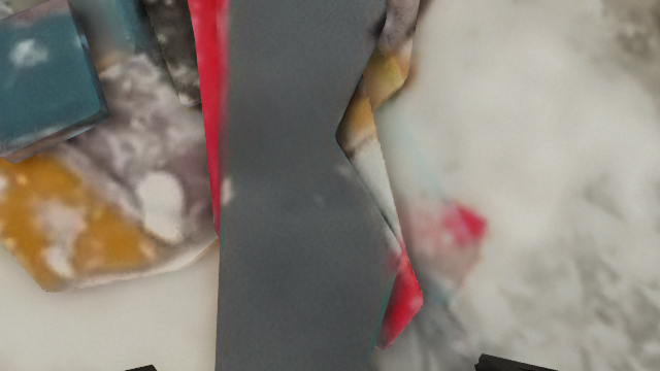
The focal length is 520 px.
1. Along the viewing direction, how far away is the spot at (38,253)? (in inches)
around 5.7 inches
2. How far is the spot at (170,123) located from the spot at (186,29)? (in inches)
around 1.1 inches
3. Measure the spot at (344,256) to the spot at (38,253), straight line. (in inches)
around 3.4 inches
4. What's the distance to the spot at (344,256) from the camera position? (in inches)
around 5.7 inches
